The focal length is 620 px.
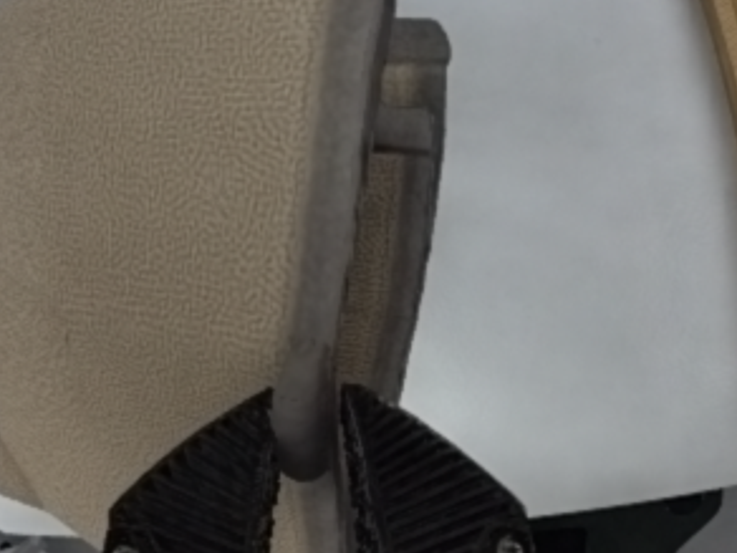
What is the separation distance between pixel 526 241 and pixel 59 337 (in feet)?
0.76

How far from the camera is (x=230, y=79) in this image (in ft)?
0.42

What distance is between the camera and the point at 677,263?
29.5cm

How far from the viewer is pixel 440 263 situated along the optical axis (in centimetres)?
33.5

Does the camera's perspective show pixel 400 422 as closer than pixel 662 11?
Yes

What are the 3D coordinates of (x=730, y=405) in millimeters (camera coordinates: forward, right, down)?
(308, 208, 68)

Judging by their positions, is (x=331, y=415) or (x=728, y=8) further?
(x=728, y=8)

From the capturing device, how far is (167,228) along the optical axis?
0.454 feet

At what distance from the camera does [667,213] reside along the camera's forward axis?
289 mm

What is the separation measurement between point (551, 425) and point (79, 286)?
11.11 inches

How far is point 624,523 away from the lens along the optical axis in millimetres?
877

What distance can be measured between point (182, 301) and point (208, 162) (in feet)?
0.11

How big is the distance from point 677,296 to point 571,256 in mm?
62

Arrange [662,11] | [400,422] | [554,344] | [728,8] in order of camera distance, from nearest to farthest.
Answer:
[400,422]
[728,8]
[662,11]
[554,344]

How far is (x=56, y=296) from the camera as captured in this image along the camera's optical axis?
0.498ft

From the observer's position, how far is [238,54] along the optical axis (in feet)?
0.42

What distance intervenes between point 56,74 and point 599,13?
23.9 centimetres

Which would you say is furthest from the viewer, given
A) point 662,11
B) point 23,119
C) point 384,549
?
point 662,11

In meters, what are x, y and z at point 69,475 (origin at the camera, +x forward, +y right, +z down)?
(0.191, -0.104, 0.068)

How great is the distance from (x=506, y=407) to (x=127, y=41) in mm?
290

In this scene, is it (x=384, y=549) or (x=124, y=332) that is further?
(x=124, y=332)

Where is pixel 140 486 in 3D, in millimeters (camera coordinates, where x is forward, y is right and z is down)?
(104, -42, 38)

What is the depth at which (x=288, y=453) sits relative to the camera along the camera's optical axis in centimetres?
12.0
